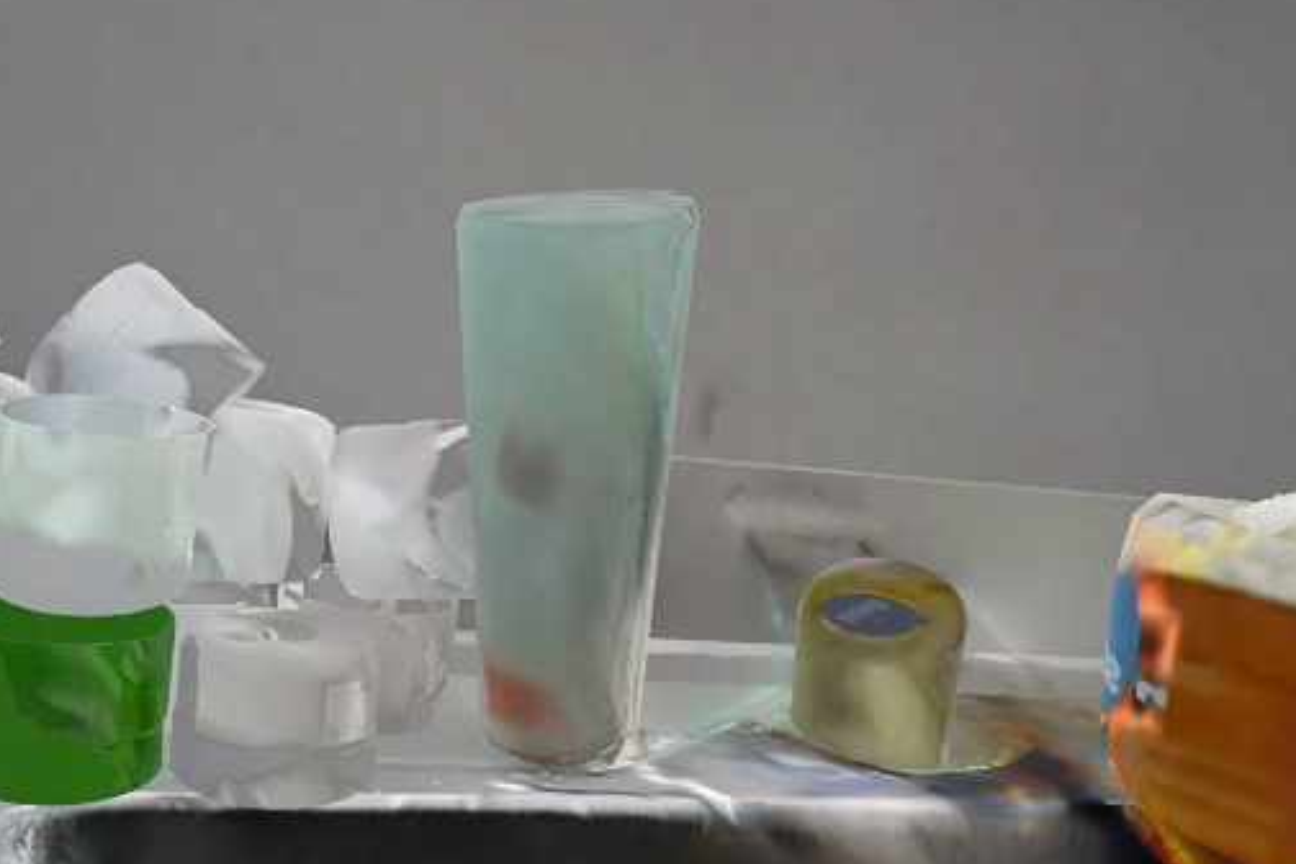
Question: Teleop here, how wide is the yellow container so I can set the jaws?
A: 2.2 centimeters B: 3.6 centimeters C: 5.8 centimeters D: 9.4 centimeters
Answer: C

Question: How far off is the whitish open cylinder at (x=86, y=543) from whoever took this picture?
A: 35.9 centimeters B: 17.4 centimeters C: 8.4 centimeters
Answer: A

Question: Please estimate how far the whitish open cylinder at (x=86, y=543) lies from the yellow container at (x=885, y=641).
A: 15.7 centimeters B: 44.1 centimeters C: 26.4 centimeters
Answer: C

